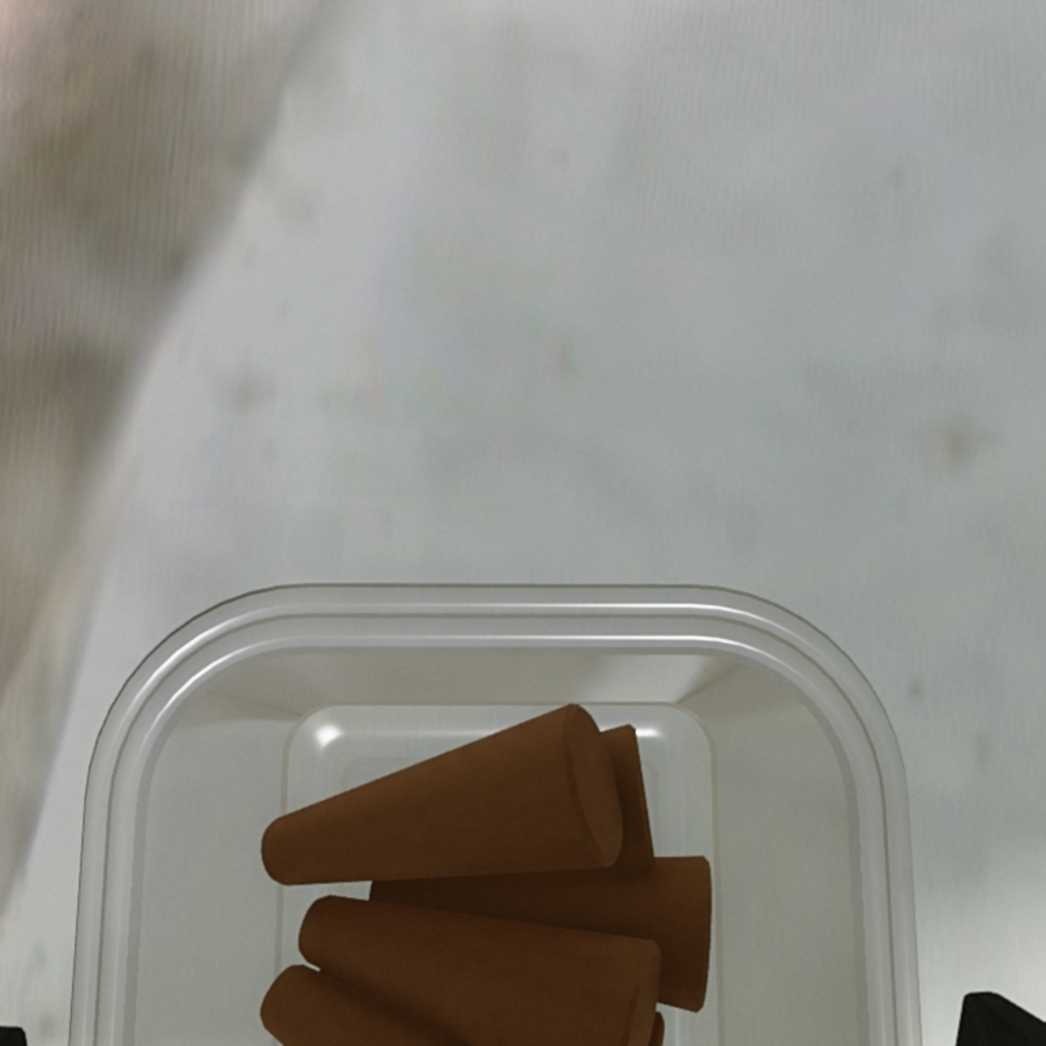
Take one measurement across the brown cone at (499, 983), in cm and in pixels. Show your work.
Real size ≈ 4.0 cm
Endpoints: (302, 955), (656, 1006)
Size in pixels = √((656 - 302)² + (1006 - 955)²) = 358 px
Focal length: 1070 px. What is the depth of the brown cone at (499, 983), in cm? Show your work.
Depth = focal length · real size / size in pixels = 1070 · 4.0 / 358 = 12.0 cm
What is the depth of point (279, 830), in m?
0.122
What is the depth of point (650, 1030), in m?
0.118
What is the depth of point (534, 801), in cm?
10.8
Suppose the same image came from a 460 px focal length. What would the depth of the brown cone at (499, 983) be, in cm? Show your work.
Depth = focal length · real size / size in pixels = 460 · 4.0 / 358 = 5.1 cm
